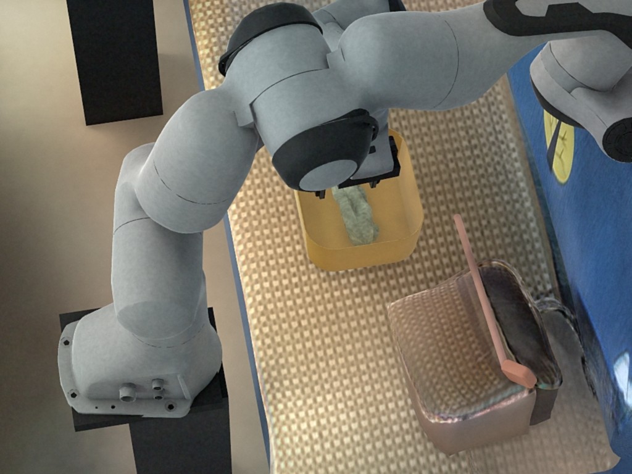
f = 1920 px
Question: Give the depth of the long pink stick near [521, 373] relative to the camera. (Unit: m)
Answer: About 2.63 metres

Question: How far into the scene is the surface at [549, 298], counting from the camera? (Unit: m)
Answer: About 2.88 metres

Question: What's the depth of the surface at [158, 183] in this frame? (Unit: m)
Answer: About 2.17 metres

Question: what depth is the surface at [89, 405] at
(Unit: m)
Answer: About 2.60 metres

Question: Estimate depth: the surface at [564, 270]. (Unit: m)
Answer: About 2.90 metres

